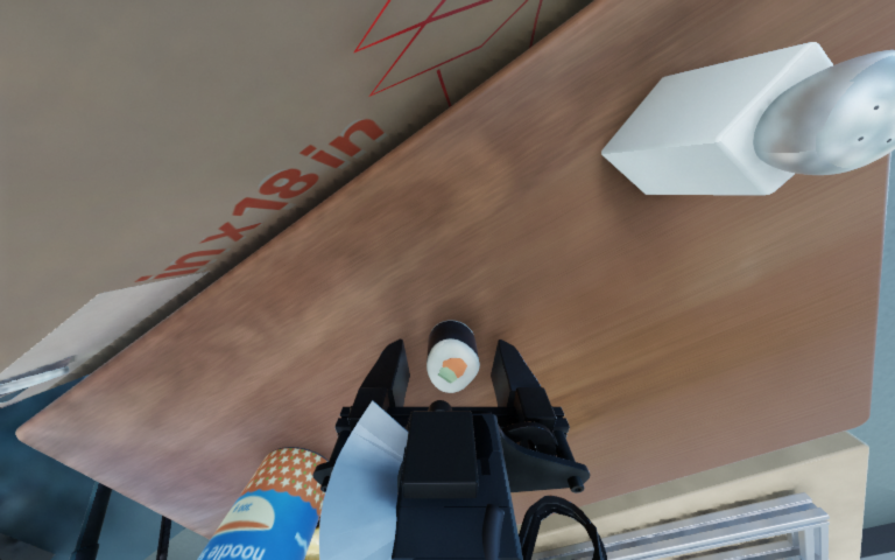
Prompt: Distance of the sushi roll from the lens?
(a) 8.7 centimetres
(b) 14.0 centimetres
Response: (b)

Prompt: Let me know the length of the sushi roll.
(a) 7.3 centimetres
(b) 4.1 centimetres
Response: (b)

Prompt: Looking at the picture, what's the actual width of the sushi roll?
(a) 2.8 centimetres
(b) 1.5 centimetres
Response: (a)

